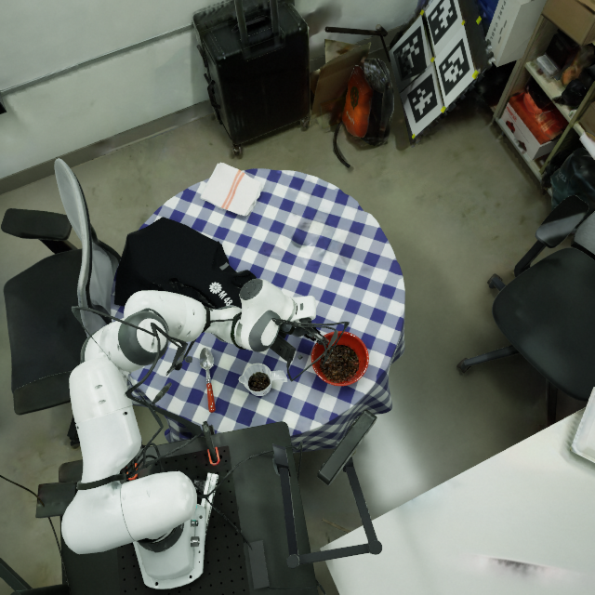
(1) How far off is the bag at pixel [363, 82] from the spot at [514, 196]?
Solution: Looks like 89 centimetres.
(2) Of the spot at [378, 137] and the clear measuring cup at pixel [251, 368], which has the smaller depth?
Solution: Going with the clear measuring cup at pixel [251, 368].
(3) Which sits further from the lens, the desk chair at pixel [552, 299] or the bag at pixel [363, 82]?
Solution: The bag is the more distant one.
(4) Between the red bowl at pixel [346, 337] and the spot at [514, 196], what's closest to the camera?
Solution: That would be the red bowl at pixel [346, 337].
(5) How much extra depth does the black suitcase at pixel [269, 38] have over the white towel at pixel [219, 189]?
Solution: by 40 centimetres
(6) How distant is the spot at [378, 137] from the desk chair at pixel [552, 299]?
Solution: Around 118 centimetres.
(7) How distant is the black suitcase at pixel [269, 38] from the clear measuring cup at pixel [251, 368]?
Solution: 141 centimetres or so.
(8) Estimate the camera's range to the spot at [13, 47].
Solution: Roughly 228 centimetres from the viewpoint.
